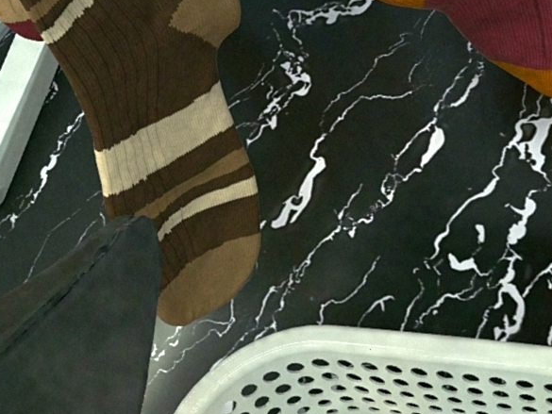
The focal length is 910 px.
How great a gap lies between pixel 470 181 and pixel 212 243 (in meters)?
0.171

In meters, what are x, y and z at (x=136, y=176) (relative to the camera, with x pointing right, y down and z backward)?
(-0.057, -0.012, -0.376)

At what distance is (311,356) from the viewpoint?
416mm

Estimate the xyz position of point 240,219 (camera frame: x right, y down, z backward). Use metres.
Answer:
(-0.017, 0.006, -0.434)

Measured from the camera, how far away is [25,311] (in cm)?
10.7

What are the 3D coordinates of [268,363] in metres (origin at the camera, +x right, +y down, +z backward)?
(-0.003, 0.071, -0.417)

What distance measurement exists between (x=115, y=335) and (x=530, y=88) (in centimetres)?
44.4

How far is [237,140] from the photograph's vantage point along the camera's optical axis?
41.2 cm

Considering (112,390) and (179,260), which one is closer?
(112,390)

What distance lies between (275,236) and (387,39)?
0.492 ft

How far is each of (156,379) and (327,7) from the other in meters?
0.268

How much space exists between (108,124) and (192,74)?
4.7cm

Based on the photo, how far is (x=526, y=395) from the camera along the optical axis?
45.5 centimetres

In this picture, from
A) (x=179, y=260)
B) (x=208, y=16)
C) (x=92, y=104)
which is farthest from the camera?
(x=179, y=260)

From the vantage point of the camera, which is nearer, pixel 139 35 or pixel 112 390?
pixel 112 390

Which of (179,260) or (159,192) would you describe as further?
(179,260)

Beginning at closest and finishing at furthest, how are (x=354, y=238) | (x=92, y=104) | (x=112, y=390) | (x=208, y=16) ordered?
(x=112, y=390), (x=92, y=104), (x=208, y=16), (x=354, y=238)

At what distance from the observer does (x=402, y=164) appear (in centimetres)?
53.8

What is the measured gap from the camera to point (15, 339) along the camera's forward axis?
10.1cm

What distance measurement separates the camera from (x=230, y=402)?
506mm

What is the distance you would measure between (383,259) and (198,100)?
0.569ft

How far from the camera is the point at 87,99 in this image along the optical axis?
0.339 meters

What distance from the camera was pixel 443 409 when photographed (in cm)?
43.3
